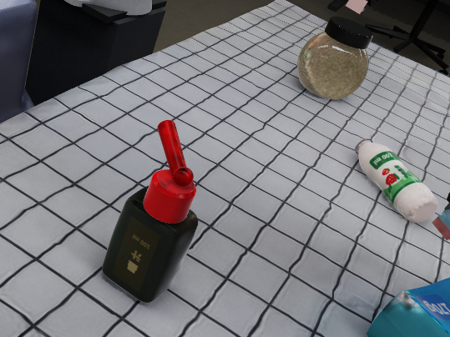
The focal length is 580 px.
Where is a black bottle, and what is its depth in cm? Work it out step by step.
Pixel: (149, 262)
Endpoints: (114, 228), (182, 262)
Span in pixels = √((182 - 114)² + (262 - 228)²) = 76 px
True span ≈ 5.3 cm
Distance from the camera = focal length · true span / span in pixels = 580 · 5.3 / 76 = 40.4 cm
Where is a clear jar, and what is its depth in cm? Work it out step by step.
Pixel: (321, 77)
Endpoints: (299, 53), (363, 81)
Span in pixels = √((363 - 299)² + (81 - 53)²) = 70 px
True span ≈ 9.5 cm
Distance from the camera = focal length · true span / span in pixels = 580 · 9.5 / 70 = 78.7 cm
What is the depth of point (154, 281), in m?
0.394
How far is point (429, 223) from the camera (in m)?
0.618
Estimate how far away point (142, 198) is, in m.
0.384
